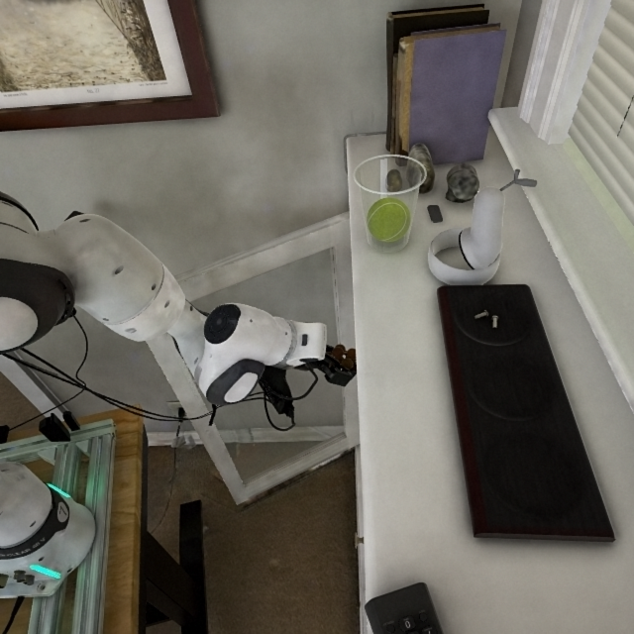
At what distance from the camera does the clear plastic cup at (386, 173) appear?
around 66.2 cm
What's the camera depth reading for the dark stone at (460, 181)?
around 70.7 cm
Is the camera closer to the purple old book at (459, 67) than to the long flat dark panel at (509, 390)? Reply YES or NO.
NO
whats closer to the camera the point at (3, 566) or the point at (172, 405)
the point at (3, 566)
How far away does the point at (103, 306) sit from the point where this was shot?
around 56.4 cm
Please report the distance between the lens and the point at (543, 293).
around 60.3 cm
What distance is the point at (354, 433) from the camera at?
around 162.5 cm
